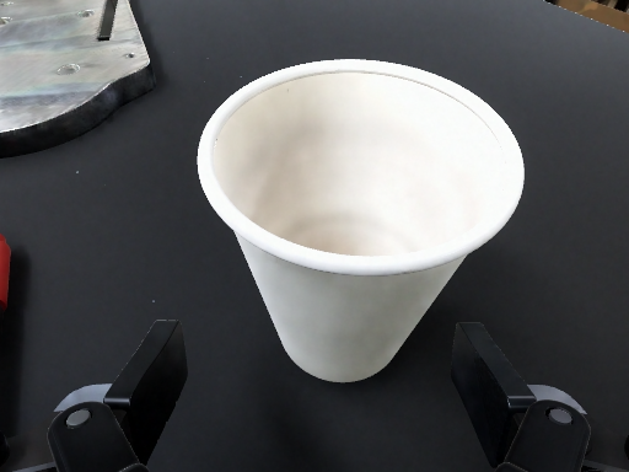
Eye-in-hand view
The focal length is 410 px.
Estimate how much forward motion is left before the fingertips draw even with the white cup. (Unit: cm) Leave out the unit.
4.9
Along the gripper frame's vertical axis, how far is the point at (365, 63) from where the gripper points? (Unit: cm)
up 8.6
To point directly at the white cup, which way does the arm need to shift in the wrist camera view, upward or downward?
up
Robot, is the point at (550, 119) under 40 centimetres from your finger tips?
yes
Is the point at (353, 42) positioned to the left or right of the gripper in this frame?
right
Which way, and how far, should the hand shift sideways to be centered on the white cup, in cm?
right 0.2
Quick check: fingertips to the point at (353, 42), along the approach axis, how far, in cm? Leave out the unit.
29.3
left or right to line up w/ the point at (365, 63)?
right
